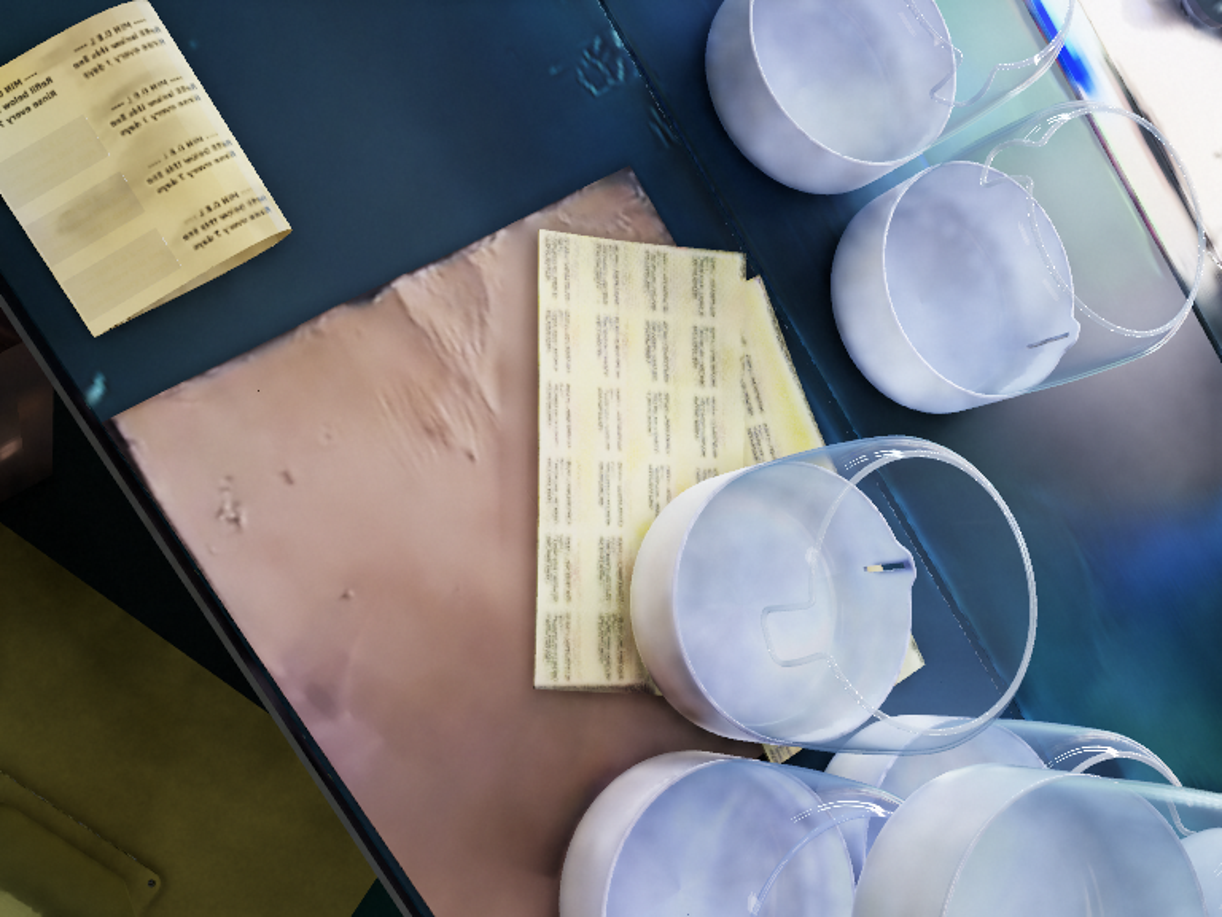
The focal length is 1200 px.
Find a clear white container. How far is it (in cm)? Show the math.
Location: (1012, 285)
Edges: (970, 143), (1065, 381)
Size in pixels = sqrt((1065 - 970)**2 + (381 - 143)**2) = 256 px
Physical size ~ 16.6 cm
Depth = focal length * physical size / size in pixels = 1200 * 16.6 / 256 = 77.8 cm
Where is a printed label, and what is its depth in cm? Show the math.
Location: (104, 284)
Edges: (74, 302), (168, 247)
Size in pixels = sqrt((168 - 74)**2 + (302 - 247)**2) = 109 px
Physical size ~ 6.0 cm
Depth = focal length * physical size / size in pixels = 1200 * 6.0 / 109 = 66.1 cm
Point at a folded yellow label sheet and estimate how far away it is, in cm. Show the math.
Location: (175, 195)
Edges: (23, 227), (214, 107)
Size in pixels = sqrt((214 - 23)**2 + (227 - 107)**2) = 226 px
Physical size ~ 12.4 cm
Depth = focal length * physical size / size in pixels = 1200 * 12.4 / 226 = 65.8 cm
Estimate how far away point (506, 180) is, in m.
0.799
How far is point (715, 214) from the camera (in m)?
0.864
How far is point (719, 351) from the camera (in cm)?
82.6
